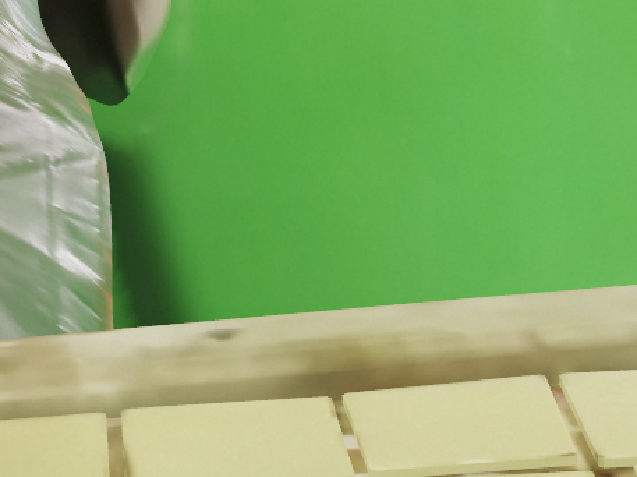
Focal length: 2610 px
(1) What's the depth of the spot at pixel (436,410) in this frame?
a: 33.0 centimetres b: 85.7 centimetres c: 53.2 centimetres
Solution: c
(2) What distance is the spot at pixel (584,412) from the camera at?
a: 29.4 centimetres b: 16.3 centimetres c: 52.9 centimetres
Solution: c
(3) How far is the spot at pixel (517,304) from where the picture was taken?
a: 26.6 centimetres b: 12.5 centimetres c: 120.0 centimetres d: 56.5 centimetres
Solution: d
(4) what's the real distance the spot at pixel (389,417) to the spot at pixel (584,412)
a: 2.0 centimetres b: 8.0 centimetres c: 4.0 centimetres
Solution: c
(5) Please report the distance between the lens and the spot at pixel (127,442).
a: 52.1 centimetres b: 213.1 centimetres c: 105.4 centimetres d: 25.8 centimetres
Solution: a
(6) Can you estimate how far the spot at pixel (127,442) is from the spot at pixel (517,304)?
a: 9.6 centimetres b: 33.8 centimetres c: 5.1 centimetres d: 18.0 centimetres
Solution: a
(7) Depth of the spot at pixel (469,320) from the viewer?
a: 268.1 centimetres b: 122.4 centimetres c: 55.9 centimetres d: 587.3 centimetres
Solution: c
